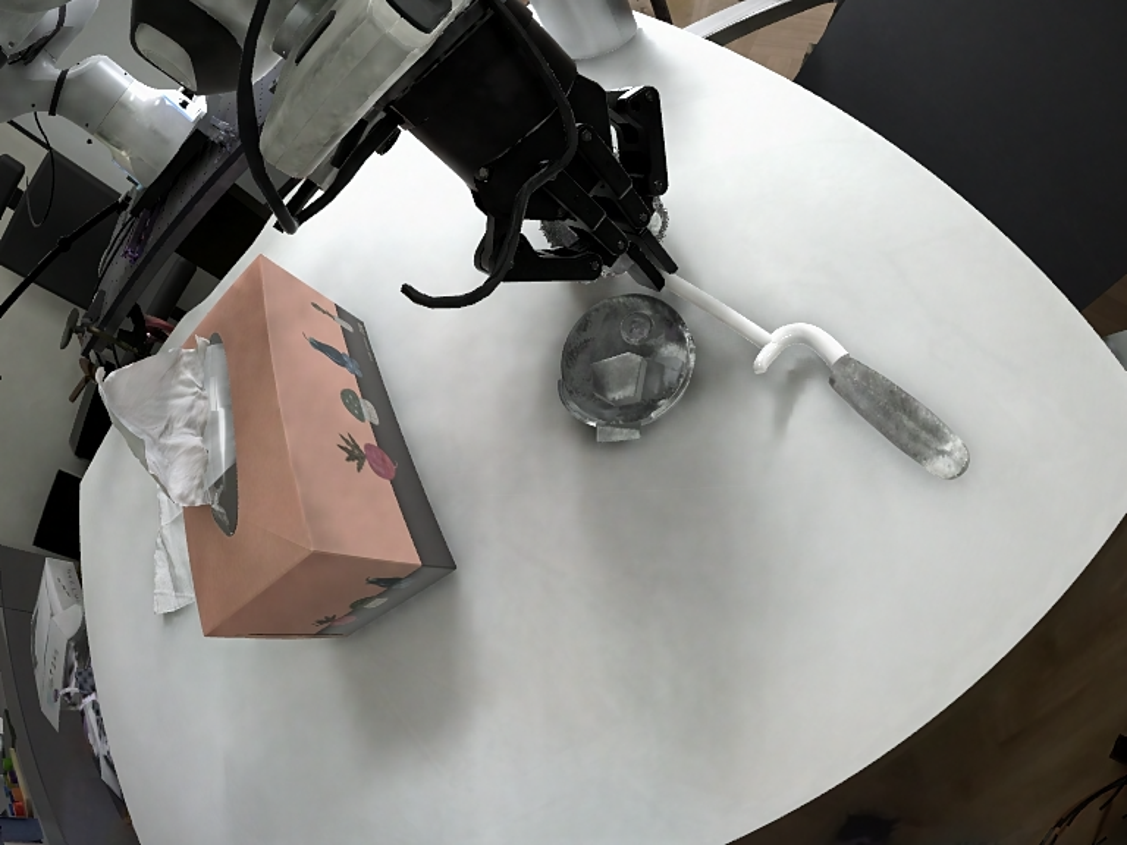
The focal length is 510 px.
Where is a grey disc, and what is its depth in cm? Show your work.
Pixel: (652, 368)
Opposite edges: (572, 414), (677, 313)
Apparent span = √((677 - 572)² + (414 - 313)²) = 146 px
Actual span ≈ 8.6 cm
Depth = focal length × actual span / apparent span = 510 × 8.6 / 146 = 30.0 cm
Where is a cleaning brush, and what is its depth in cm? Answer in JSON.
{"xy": [932, 455], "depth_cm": 20.2}
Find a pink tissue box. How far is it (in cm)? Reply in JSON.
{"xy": [363, 531], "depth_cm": 24.6}
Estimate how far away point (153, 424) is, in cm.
22.5
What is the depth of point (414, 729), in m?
0.29
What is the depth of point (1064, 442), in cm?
18.8
